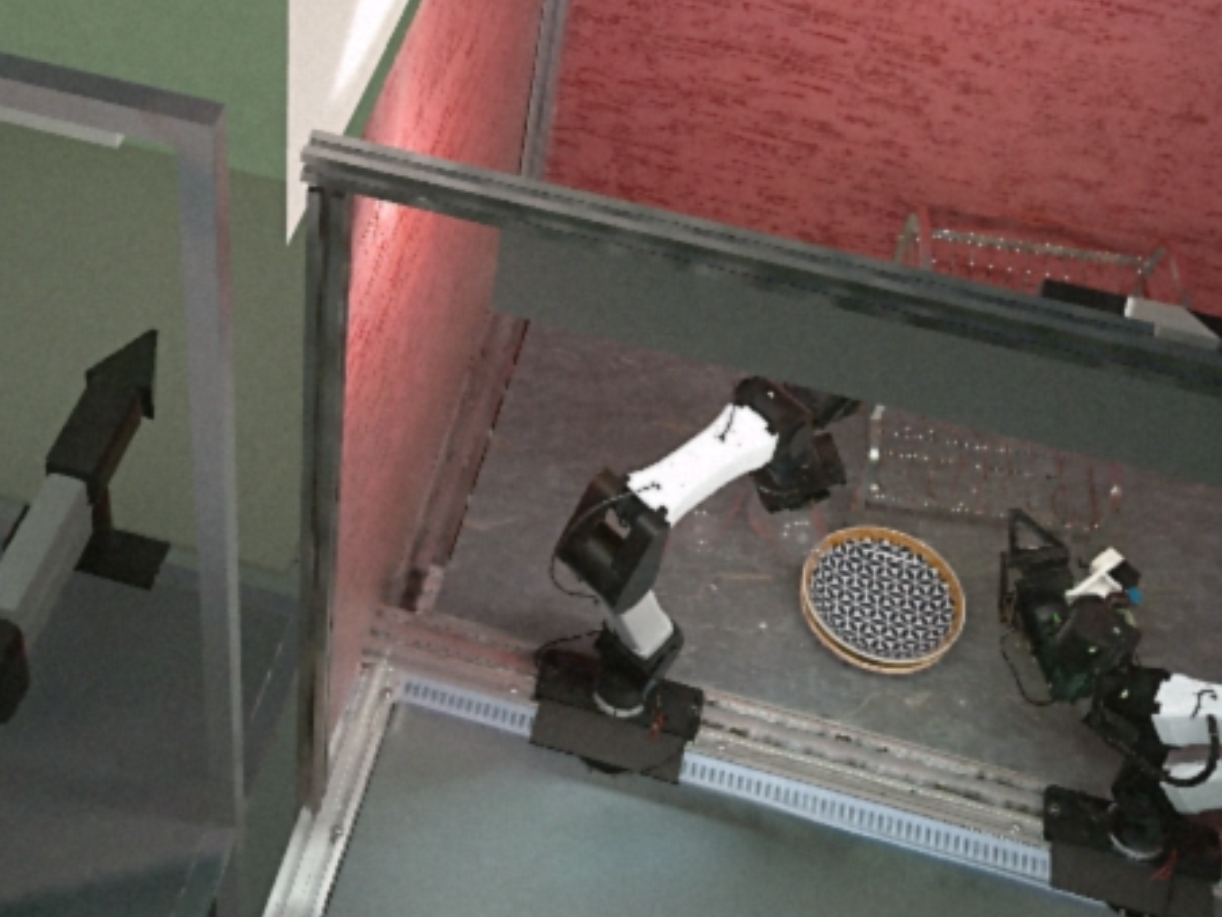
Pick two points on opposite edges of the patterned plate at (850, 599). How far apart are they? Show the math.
Physical size ≈ 19.8 cm
Edge pixels: (805, 595), (961, 595)
Size in the image = 961 - 805 = 156 px
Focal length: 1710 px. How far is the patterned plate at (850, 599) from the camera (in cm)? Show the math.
Distance from the camera = focal length · physical size / size in the image = 1710 · 19.8 / 156 = 217.0 cm
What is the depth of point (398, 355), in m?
1.81
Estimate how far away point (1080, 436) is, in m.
1.27
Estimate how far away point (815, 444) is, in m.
1.99
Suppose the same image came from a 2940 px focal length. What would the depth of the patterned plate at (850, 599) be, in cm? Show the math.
Distance from the camera = focal length · physical size / size in the image = 2940 · 19.8 / 156 = 373.2 cm
